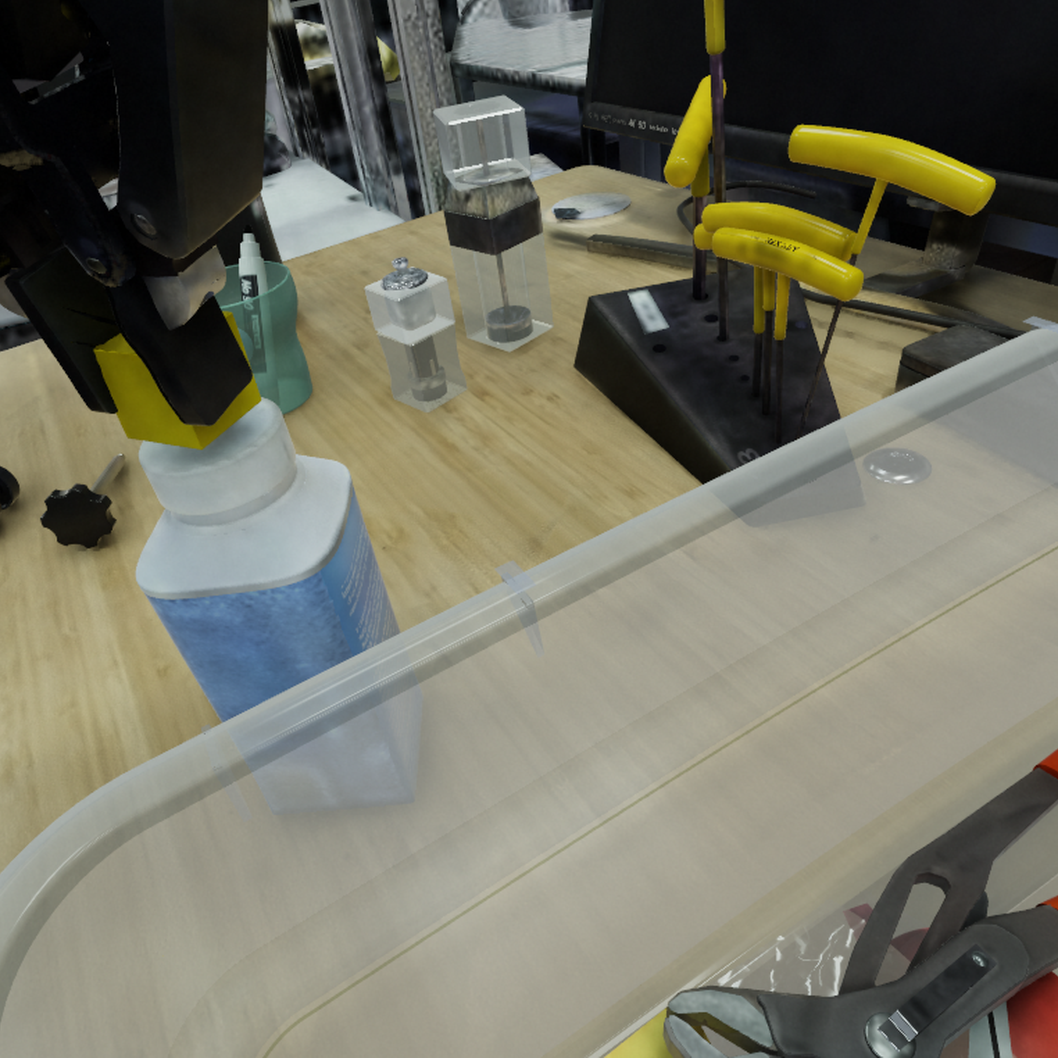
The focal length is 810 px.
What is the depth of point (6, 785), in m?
0.324
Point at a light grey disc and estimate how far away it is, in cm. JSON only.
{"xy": [594, 208], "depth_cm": 77.2}
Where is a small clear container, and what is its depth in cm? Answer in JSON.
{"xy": [410, 336], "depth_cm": 48.0}
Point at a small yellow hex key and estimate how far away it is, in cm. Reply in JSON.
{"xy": [729, 246], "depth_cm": 36.4}
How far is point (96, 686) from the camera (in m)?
0.361
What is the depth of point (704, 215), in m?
0.385
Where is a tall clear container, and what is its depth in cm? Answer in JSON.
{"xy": [507, 263], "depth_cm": 52.9}
